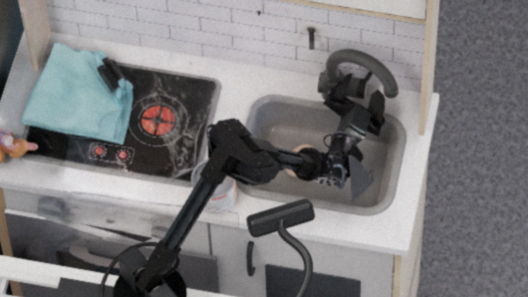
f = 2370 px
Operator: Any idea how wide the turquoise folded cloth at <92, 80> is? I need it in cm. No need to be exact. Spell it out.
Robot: Fifteen centimetres.
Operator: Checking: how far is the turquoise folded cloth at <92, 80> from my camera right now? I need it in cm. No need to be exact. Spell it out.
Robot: Three hundred sixty-four centimetres.
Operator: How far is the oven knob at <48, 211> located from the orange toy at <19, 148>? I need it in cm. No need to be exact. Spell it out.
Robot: Eleven centimetres.
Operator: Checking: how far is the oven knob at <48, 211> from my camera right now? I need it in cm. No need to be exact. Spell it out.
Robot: Three hundred sixty-one centimetres.
